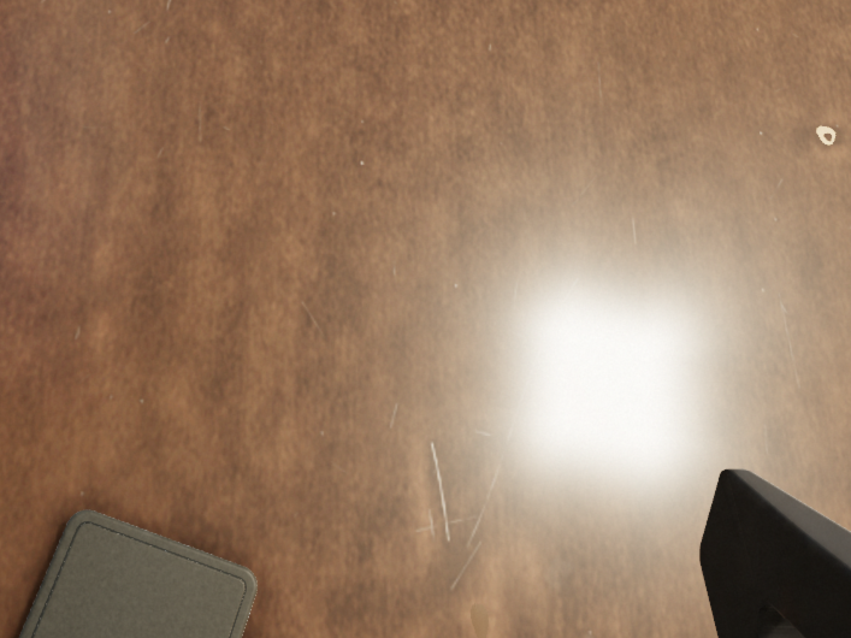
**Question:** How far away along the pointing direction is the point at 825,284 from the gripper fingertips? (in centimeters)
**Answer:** Estimated 25.3 cm.

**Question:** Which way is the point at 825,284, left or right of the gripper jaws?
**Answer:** Right, judging by the image.

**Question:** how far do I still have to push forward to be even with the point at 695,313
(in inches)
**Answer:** Looks like 9.1 in.

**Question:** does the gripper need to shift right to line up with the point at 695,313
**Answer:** Yes

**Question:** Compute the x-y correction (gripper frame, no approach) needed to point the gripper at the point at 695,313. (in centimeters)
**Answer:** It's 14.1 cm to the right and 11.7 cm down.

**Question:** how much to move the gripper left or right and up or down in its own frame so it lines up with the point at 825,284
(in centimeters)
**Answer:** The sideways and vertical offset from the gripper's axis to the point at 825,284 is 20.0 cm to the right and 11.4 cm down.

